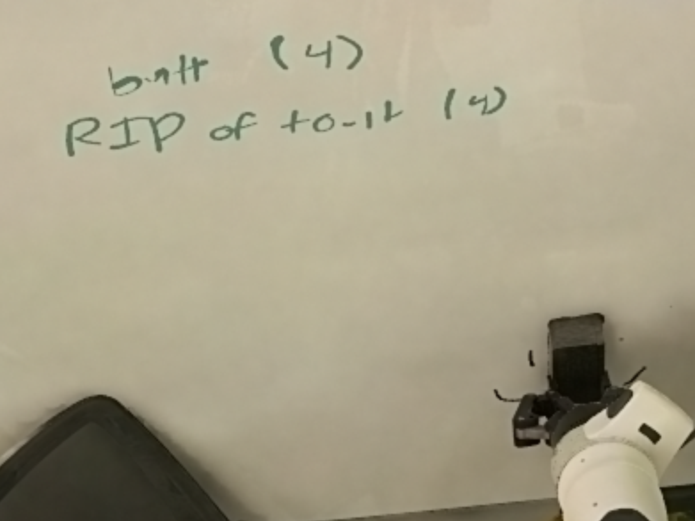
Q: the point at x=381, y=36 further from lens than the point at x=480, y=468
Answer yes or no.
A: no
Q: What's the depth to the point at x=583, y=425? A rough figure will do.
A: about 3.3 meters
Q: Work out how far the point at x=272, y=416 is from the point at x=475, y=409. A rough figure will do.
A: about 0.2 meters
